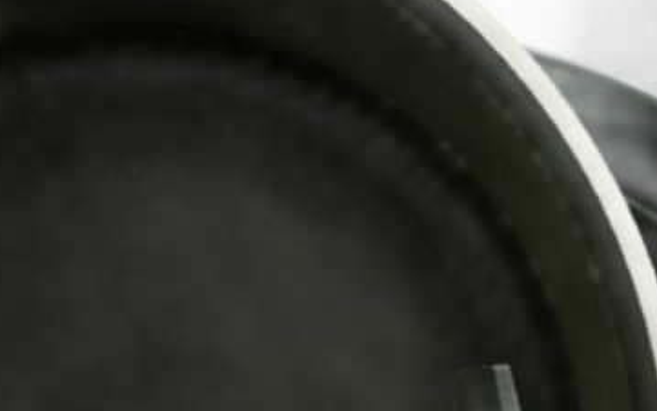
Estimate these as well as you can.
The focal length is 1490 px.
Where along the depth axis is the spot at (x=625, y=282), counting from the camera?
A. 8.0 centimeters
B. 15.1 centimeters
B
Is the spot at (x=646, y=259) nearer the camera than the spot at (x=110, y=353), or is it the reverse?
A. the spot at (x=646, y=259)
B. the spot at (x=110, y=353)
A
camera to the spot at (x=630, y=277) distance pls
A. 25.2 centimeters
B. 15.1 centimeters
B
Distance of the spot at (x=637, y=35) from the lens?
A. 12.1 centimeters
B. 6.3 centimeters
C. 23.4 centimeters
C
